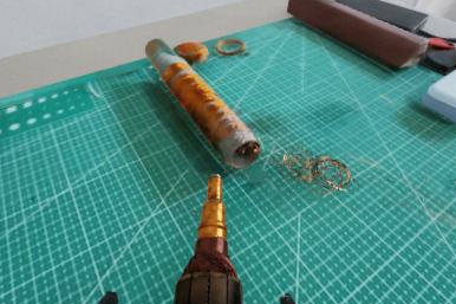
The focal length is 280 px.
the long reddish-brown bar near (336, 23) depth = 350 mm
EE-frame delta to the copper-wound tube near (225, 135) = right 9 mm, up 33 mm and forward 99 mm
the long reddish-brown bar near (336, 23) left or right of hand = right
